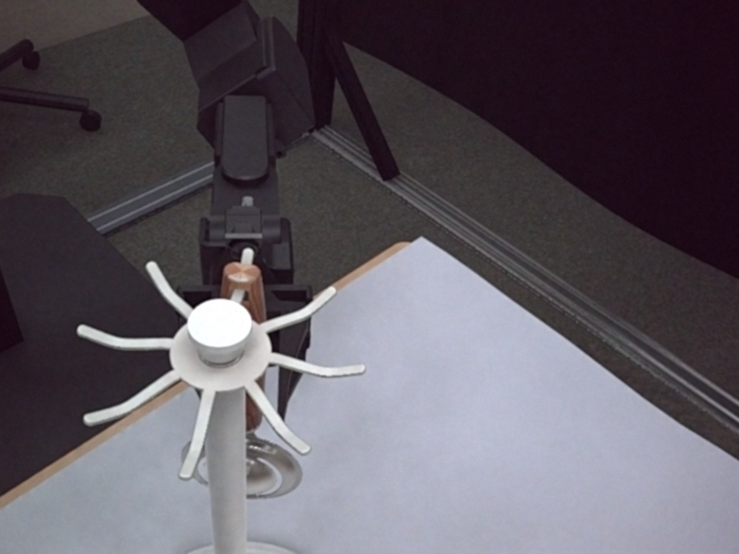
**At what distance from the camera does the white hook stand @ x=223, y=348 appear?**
0.28 meters

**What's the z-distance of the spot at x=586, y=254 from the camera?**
1.91 meters

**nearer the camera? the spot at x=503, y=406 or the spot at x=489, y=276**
the spot at x=503, y=406

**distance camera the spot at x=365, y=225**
1.89 meters

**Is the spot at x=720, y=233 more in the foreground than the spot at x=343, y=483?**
no

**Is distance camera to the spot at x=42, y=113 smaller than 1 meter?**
no

